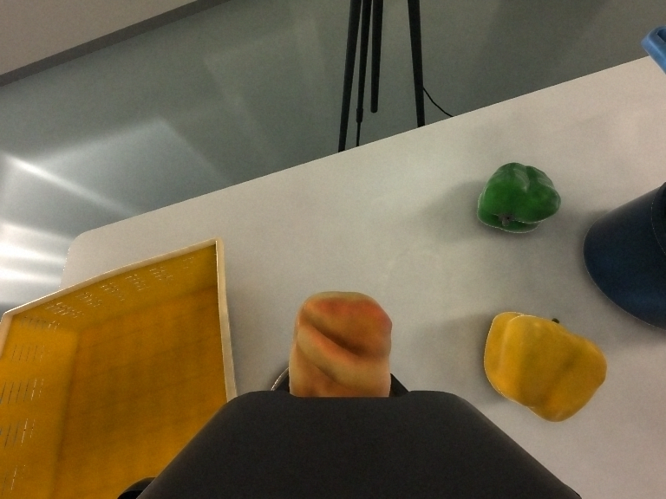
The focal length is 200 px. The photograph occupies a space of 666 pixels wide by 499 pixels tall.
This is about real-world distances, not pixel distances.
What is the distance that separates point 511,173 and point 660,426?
29.2 centimetres

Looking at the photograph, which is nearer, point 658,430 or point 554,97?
point 658,430

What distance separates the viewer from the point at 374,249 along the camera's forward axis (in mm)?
304

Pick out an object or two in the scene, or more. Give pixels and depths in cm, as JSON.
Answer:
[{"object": "yellow bell pepper", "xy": [551, 360], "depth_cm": 17.8}, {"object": "green bell pepper", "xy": [513, 198], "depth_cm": 23.3}]

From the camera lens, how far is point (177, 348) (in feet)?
0.946

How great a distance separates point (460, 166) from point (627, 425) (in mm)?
346

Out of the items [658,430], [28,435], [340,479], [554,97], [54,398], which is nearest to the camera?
[340,479]

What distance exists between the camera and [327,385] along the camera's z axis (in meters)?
0.103

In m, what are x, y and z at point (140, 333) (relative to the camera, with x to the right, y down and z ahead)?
(-0.291, 0.128, 0.305)

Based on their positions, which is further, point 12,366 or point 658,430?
point 12,366

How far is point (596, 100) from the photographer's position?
0.329 meters

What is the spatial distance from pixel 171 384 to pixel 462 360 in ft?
1.241

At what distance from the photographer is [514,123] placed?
33.8 centimetres

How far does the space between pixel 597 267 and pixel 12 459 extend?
73.2 cm

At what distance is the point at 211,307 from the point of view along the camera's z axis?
0.302 meters

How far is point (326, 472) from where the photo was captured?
0.061ft

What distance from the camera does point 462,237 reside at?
289mm

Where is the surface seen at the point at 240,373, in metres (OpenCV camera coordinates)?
(-0.126, 0.169, 0.275)
